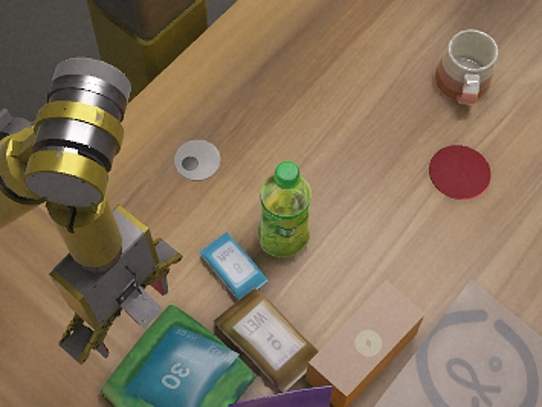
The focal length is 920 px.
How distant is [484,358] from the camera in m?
1.211

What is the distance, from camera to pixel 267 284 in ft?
4.105

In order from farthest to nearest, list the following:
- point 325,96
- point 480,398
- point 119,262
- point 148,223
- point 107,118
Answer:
point 325,96, point 148,223, point 480,398, point 119,262, point 107,118

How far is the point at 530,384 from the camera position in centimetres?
119.7

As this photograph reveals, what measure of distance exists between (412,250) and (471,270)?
0.269ft

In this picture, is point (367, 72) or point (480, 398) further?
point (367, 72)

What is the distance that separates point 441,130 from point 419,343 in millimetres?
331

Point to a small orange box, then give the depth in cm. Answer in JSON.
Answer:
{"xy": [362, 365], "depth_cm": 112.6}

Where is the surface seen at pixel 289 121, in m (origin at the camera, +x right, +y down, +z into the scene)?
(0.027, -0.123, 1.366)

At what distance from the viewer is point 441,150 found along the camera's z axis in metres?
1.346

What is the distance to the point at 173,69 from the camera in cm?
140.2

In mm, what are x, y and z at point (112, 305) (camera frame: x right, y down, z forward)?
(-153, 99, 886)

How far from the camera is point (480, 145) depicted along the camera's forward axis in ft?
4.443

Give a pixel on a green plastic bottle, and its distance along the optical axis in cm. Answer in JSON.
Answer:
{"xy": [289, 235], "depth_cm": 119.9}

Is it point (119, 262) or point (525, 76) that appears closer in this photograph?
point (119, 262)

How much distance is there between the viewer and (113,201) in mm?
1300

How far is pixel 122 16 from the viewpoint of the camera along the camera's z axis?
1380mm

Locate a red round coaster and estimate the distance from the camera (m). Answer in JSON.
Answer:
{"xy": [455, 173], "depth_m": 1.329}

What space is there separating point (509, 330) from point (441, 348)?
9.4 centimetres

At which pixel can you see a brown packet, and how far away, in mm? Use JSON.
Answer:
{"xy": [284, 357], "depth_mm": 1175}

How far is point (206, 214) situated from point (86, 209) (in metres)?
0.572
